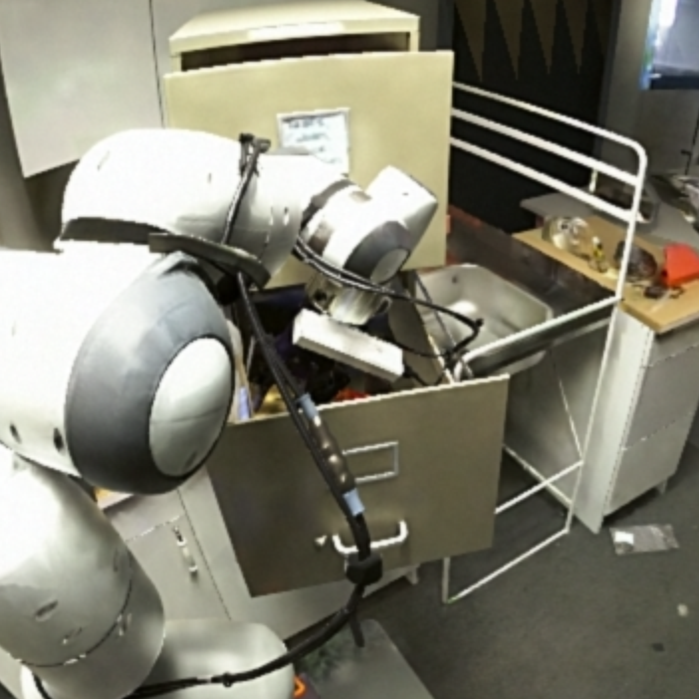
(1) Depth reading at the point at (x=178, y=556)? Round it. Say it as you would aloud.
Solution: one hundred forty-one centimetres
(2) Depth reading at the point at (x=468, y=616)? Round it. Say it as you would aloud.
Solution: one hundred eighty-eight centimetres
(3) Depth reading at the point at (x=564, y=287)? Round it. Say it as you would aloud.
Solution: one hundred seventy-seven centimetres
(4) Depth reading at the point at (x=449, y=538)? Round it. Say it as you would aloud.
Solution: eighty-five centimetres
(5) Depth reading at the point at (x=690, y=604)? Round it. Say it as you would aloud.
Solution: one hundred eighty centimetres
